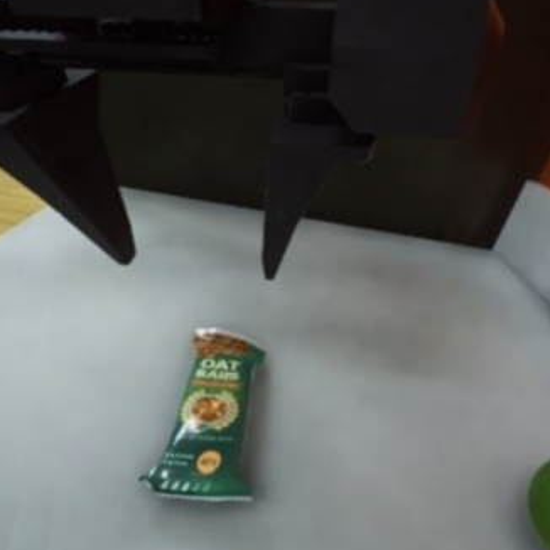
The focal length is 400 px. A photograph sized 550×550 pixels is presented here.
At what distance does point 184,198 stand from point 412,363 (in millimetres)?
404

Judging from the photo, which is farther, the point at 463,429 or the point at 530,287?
the point at 530,287

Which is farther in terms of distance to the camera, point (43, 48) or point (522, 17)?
point (522, 17)

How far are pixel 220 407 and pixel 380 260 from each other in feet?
1.128

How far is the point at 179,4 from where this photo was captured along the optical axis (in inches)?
4.02

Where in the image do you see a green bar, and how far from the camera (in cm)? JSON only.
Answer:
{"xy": [206, 400], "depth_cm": 21.8}

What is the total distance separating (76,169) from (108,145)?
45.5 cm

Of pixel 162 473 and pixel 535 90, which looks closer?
pixel 162 473

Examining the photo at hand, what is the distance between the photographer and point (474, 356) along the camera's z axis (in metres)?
0.342

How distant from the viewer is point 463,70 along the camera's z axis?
9.7 cm

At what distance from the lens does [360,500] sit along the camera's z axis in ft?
0.656

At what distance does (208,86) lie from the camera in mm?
533

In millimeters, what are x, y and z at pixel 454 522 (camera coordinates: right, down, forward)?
(99, 137, 195)

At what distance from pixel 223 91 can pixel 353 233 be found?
0.802 feet

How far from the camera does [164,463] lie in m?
0.184

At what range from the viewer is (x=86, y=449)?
20.6 centimetres

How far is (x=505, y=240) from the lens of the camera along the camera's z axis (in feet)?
1.898

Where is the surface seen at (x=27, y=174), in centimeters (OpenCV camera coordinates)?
(-8.3, -3.1, 14.3)
